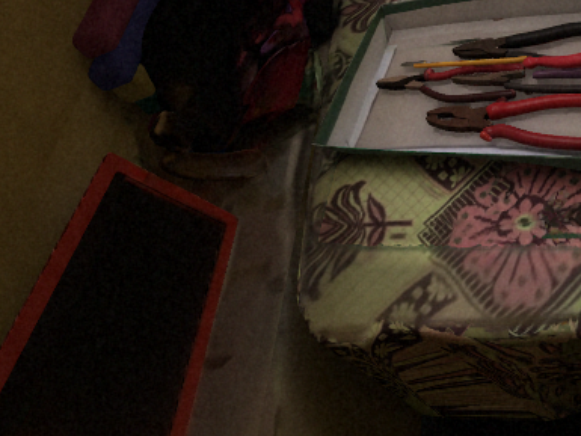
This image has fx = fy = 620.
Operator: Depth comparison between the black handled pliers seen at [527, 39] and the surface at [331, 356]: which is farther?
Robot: The surface at [331, 356].
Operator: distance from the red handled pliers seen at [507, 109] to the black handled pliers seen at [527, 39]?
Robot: ~107mm.
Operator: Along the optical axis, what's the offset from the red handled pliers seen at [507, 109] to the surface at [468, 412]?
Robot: ~143mm.
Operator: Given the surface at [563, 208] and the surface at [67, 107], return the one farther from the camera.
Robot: The surface at [67, 107].
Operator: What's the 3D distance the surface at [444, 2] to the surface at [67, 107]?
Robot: ~509mm.
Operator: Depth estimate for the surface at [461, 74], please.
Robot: ~748mm.
